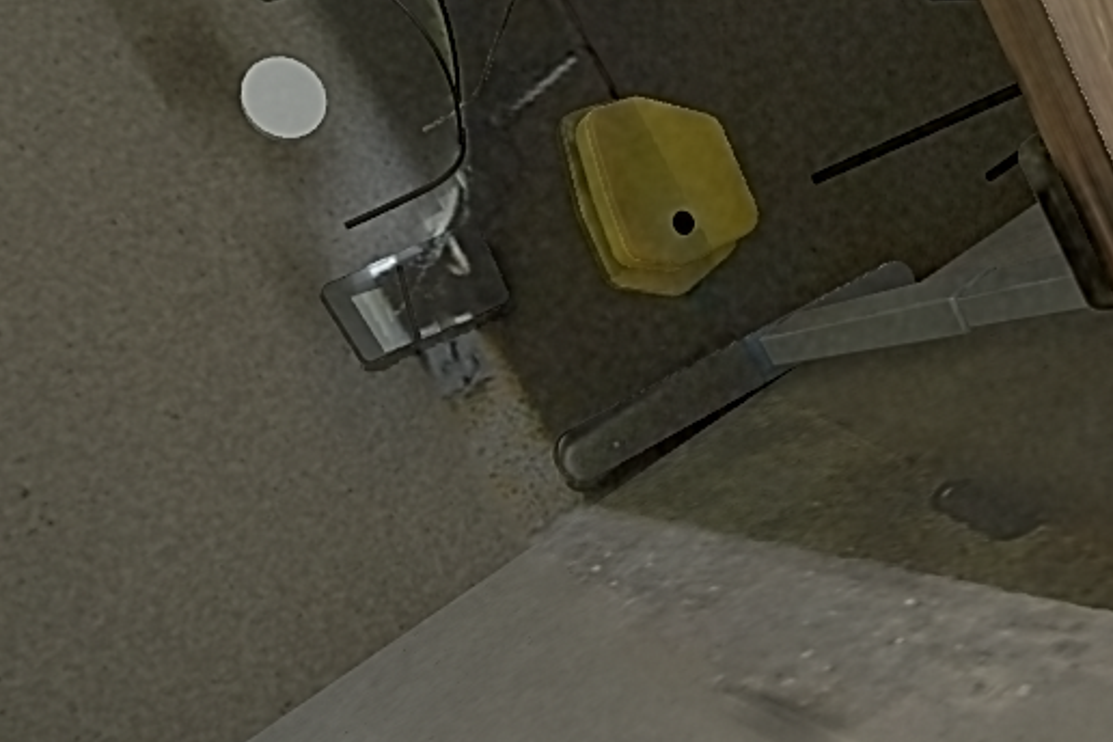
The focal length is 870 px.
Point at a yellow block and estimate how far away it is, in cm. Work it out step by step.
Position in the image: (626, 158)
Edges: (618, 101), (697, 282)
Size in the image = sqrt((697 - 618)^2 + (282 - 101)^2) = 197 px
Actual size ≈ 27.1 cm
Distance from the camera = focal length * actual size / size in the image = 870 * 27.1 / 197 = 119.7 cm
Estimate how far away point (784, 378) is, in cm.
130.4
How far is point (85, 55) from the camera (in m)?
1.004
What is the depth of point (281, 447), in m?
1.061
